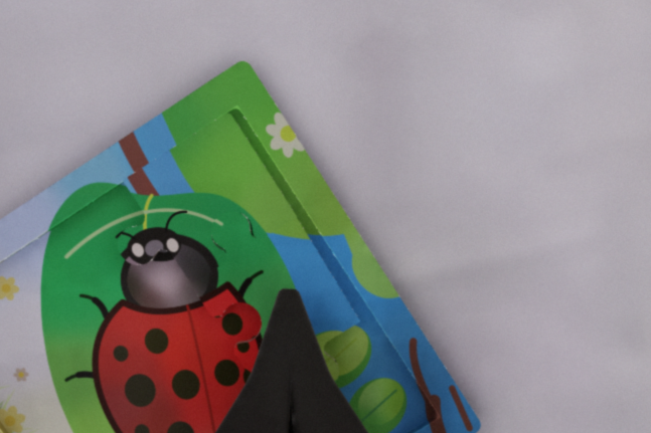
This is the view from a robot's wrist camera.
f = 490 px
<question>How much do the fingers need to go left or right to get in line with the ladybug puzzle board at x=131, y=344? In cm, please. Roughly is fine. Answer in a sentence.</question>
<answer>Measured sideways from the fingers, the position of the ladybug puzzle board at x=131, y=344 is 5 centimetres left.</answer>
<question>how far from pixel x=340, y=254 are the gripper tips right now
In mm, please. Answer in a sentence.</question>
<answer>Pixel x=340, y=254 sits 38 millimetres from the gripper's fingertips.</answer>
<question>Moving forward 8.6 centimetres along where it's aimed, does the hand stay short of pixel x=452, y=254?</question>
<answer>No.</answer>
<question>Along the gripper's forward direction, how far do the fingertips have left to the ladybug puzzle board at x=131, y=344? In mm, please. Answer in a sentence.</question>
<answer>The along-axis distance from the fingertips to the ladybug puzzle board at x=131, y=344 works out to 12 millimetres.</answer>
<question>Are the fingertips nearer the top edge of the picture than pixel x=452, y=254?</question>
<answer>No.</answer>
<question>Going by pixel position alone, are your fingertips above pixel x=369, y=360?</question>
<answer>Yes.</answer>
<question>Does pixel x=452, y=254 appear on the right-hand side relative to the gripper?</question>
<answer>Yes.</answer>
